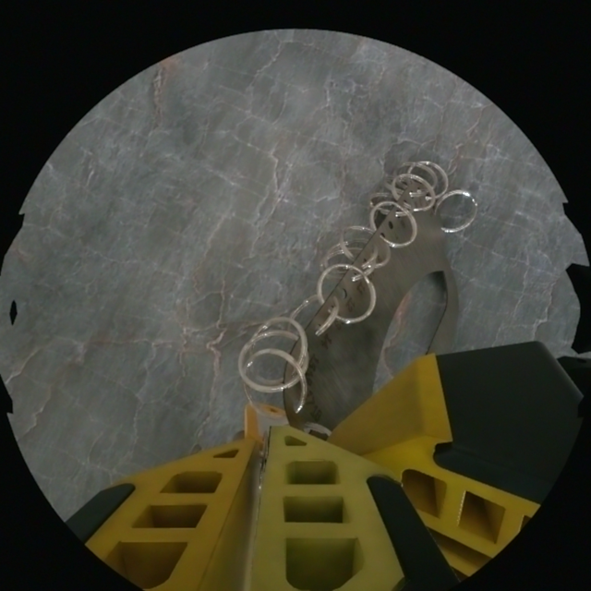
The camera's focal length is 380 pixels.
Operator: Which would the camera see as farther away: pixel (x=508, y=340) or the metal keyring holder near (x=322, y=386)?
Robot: Pixel (x=508, y=340).
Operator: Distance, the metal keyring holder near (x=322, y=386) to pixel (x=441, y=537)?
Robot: Around 5.3 centimeters.
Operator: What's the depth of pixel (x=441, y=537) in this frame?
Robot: Around 9.0 centimeters.
